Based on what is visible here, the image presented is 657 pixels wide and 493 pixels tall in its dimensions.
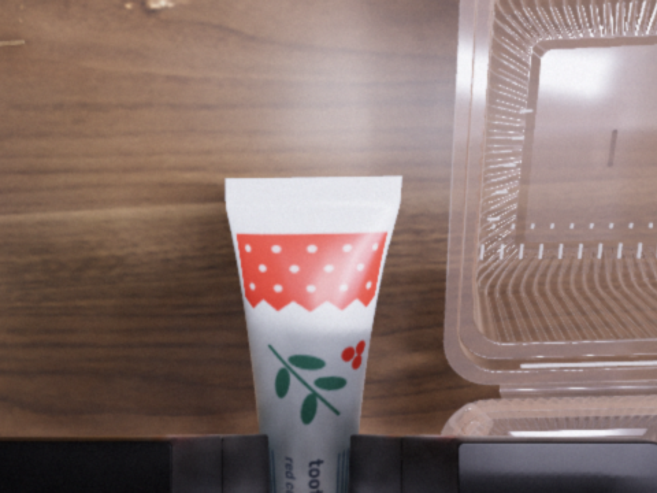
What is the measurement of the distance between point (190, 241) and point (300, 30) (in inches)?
3.56

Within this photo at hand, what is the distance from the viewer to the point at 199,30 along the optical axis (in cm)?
16.5

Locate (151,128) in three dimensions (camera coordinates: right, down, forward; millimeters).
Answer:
(-68, -45, 171)

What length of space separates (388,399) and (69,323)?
0.139 m

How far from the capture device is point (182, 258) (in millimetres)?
182

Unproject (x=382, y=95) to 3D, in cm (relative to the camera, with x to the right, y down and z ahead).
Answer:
(2.0, -5.7, 17.4)

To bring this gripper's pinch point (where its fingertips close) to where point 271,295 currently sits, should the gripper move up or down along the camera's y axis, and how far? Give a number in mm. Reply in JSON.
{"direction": "up", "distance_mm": 43}

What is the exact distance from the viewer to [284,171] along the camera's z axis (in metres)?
0.178

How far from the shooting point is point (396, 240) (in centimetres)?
18.6

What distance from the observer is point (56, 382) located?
19.0cm

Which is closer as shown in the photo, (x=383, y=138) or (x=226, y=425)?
(x=383, y=138)

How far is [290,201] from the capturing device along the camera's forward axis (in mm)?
100

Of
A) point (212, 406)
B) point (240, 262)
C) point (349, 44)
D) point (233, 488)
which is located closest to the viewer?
point (233, 488)

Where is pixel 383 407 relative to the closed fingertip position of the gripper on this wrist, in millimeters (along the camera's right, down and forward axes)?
(28, 16, 79)

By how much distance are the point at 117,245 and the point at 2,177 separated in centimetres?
5.1

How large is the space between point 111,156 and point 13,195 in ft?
0.140

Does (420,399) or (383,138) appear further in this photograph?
(420,399)

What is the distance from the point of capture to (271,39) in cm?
16.7

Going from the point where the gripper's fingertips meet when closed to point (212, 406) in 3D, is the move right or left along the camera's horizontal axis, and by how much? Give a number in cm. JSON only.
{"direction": "left", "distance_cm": 4.7}

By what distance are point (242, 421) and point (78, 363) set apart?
0.074 m

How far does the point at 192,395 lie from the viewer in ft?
0.638

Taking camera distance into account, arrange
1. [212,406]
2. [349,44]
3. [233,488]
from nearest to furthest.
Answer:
[233,488] < [349,44] < [212,406]

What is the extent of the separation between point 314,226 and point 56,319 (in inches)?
5.62

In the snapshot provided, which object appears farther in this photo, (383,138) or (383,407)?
(383,407)

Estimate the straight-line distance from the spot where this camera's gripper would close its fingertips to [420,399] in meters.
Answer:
0.091

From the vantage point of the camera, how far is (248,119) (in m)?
0.173

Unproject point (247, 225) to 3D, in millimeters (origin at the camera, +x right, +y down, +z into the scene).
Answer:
(-18, -5, 100)
